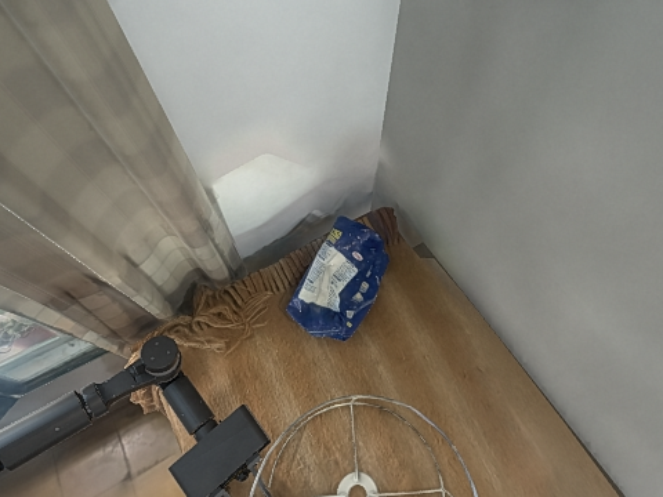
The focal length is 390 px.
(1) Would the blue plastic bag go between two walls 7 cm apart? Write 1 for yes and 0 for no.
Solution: 0
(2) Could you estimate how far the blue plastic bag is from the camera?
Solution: About 87.8 cm from the camera.
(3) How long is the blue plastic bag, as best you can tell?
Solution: 27.4 cm end to end.
